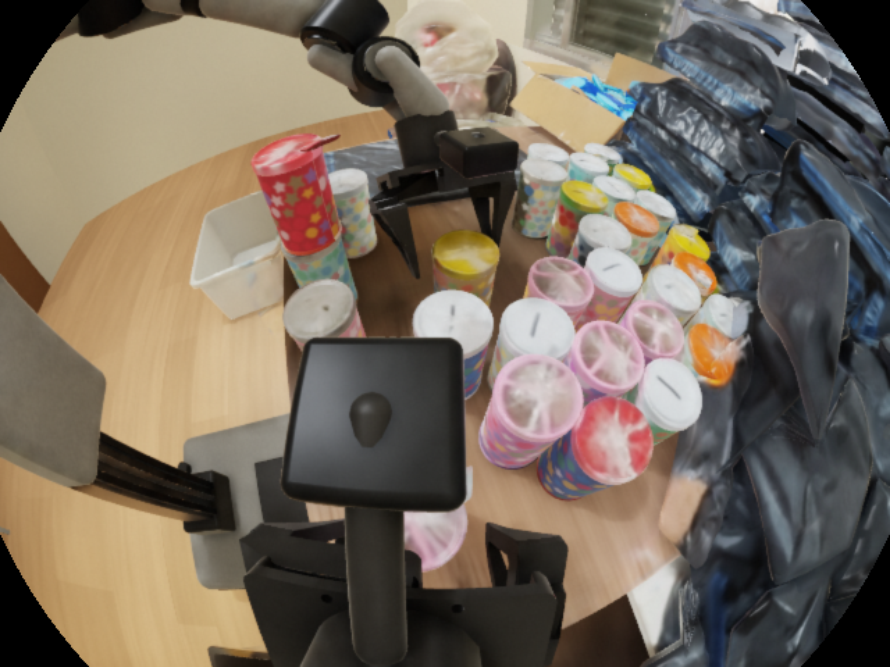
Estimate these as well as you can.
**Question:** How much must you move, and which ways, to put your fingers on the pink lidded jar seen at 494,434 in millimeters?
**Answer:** 52 to the right, 49 up, 57 forward

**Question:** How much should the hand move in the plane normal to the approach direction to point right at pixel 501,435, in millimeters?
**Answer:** 56 to the right, 51 up

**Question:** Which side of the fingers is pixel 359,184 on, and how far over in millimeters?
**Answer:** 83 to the left

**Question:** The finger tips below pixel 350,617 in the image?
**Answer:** no

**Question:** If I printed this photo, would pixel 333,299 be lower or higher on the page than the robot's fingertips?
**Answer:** higher

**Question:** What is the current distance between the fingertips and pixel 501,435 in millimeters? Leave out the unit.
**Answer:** 88

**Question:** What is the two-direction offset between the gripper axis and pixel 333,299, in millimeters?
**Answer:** 74 to the left, 152 up

